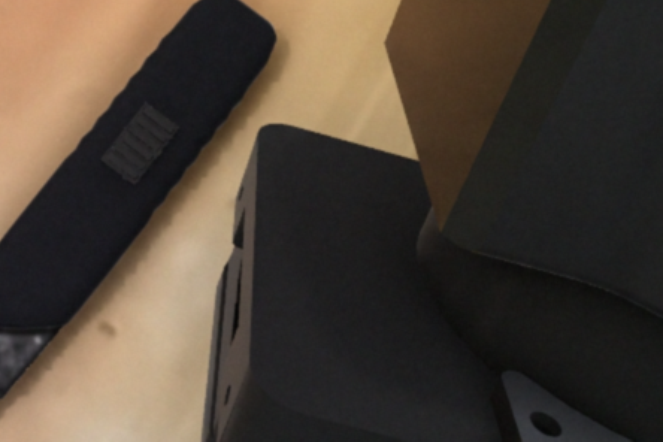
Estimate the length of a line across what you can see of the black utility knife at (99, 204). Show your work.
Actual size: about 2.3 cm
Edge pixels: (56, 169), (138, 235)
Size in pixels = sqrt((138 - 56)^2 + (235 - 169)^2) = 105 px
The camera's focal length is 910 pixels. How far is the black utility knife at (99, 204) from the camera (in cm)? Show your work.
Distance from the camera = focal length * actual size / size in pixels = 910 * 2.3 / 105 = 19.9 cm
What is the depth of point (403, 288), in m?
0.114
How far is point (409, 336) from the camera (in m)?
0.106
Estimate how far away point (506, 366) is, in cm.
10.3
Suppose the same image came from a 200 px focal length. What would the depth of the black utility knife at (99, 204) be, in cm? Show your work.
Distance from the camera = focal length * actual size / size in pixels = 200 * 2.3 / 105 = 4.4 cm
